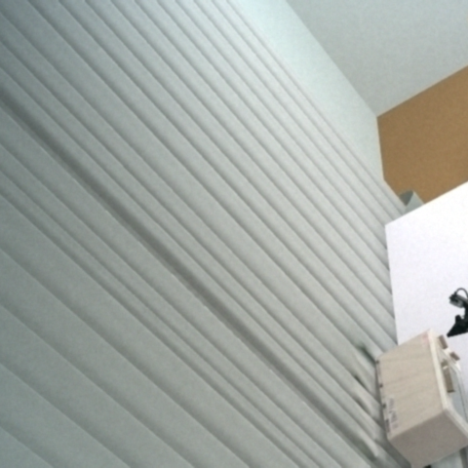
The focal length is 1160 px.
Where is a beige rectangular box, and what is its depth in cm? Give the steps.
Pixel: (431, 400)
Edge pixels: (411, 338), (436, 461)
Span in the image = √((436 - 411)² + (461 - 338)²) = 126 px
Physical span ≈ 39.6 cm
Distance = focal length × physical span / span in the image = 1160 × 39.6 / 126 = 364.6 cm
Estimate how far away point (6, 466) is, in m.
2.016
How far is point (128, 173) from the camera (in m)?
2.903
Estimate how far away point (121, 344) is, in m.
2.519
